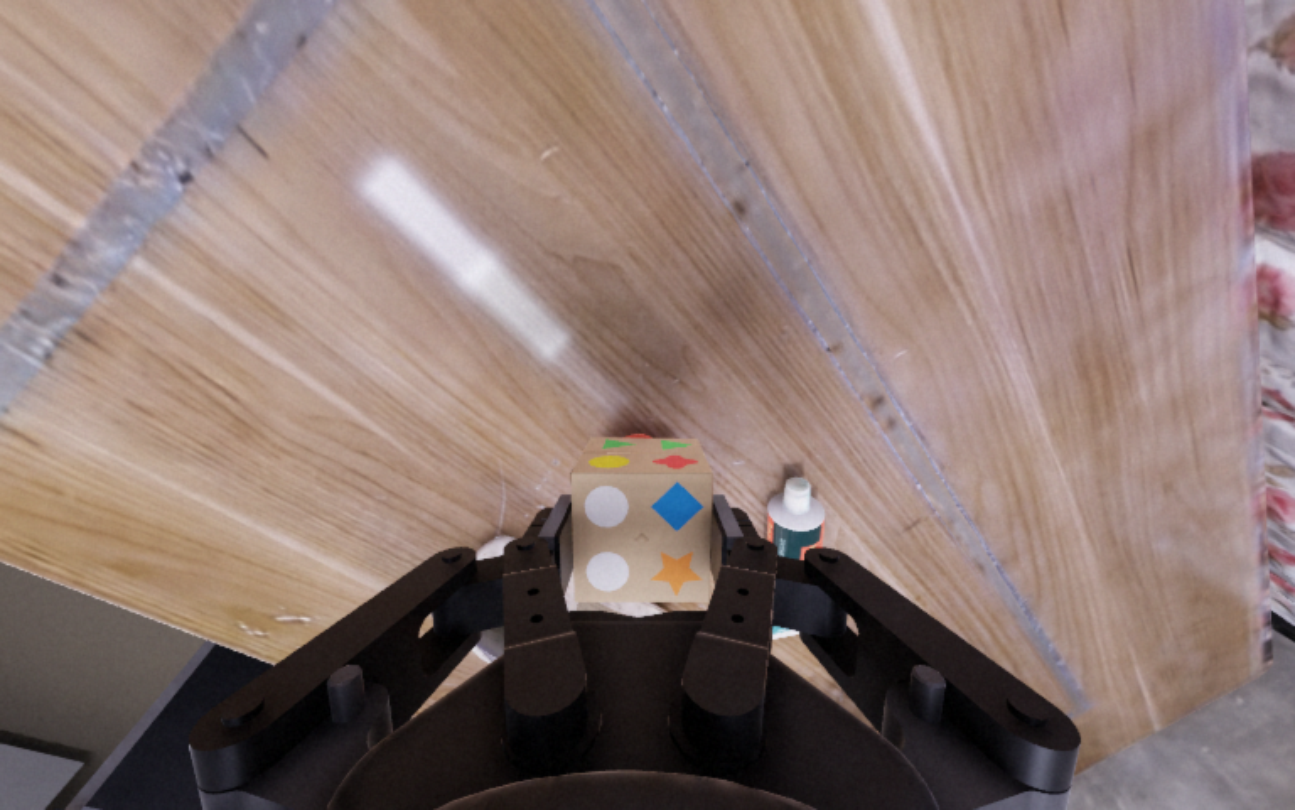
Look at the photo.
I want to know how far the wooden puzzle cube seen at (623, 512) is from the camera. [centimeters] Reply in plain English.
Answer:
Depth: 14.4 cm.
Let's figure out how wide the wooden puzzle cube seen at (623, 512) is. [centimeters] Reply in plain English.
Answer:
About 4.8 cm, judging by the image.
